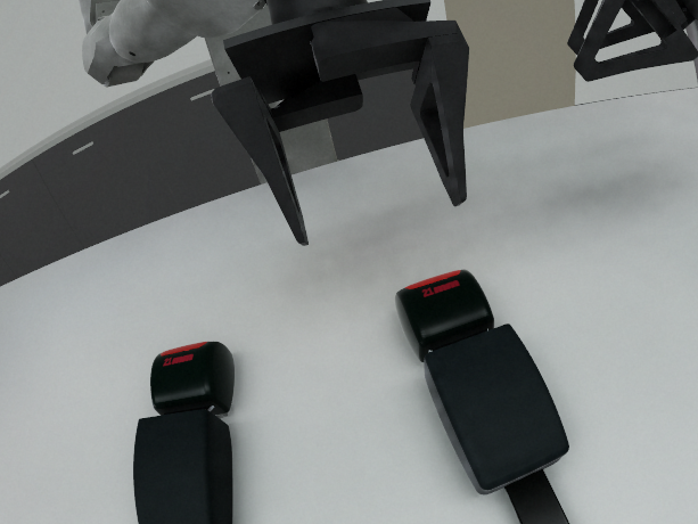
Measured from the camera, the black seat belt buckle @ <509, 399> is 5.7 in away.
The black belt extender @ <191, 378> lies at roughly 7.6 in from the camera.
Between the point at <516, 197> and the point at <437, 76>, the lens is nearest to the point at <437, 76>.
Relative to the camera, the point at <671, 457> sits at a depth of 4.6 in.
How much farther the point at <692, 117> is than the point at <509, 428> from the camera: 8.6 in.
